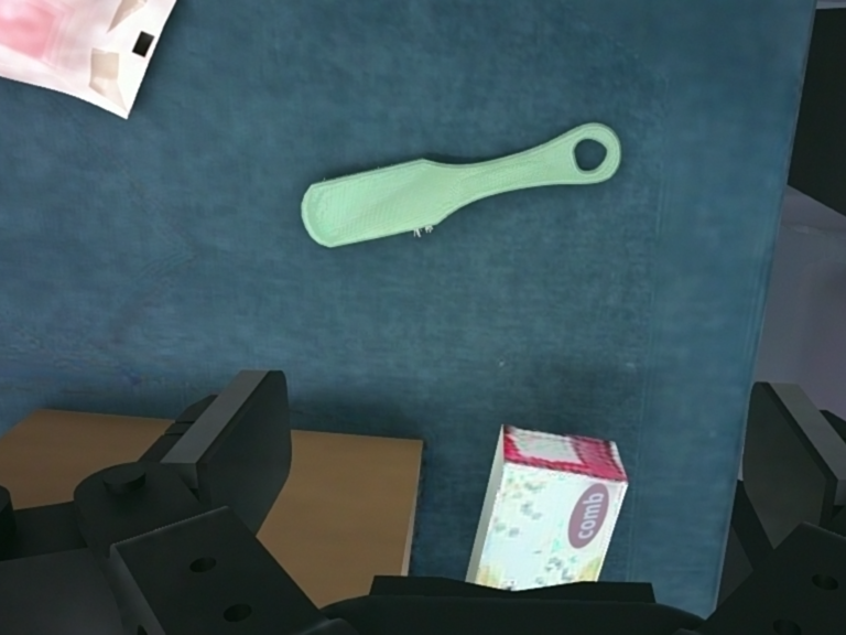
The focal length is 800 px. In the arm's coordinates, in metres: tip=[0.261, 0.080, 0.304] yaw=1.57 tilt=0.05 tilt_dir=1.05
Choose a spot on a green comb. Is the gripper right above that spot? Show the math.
Green comb: at (335, 207)
Where the gripper would land: (501, 169)
Error right in the picture ≈ -0.084 m
Error up in the picture ≈ -0.020 m
Picture right, in the arm's axes = (cos(yaw), sin(yaw)) = (cos(1.57), sin(1.57)) = (0.001, 1.000)
Picture up, in the arm's axes = (-sin(yaw), cos(yaw)) = (-1.000, 0.001)
Move = error right × picture right + error up × picture up = -0.084 × (0.001, 1.000) + (-0.020) × (-1.000, 0.001) = (0.020, -0.084) m
Target = tip + move = (0.261, 0.080) + (0.020, -0.084) = (0.281, -0.004) m
Distance to move = √(0.020² + (-0.084)²) = 0.086 m
Lined up (within 0.02 m)? 0.086 ≥ 0.02, so no
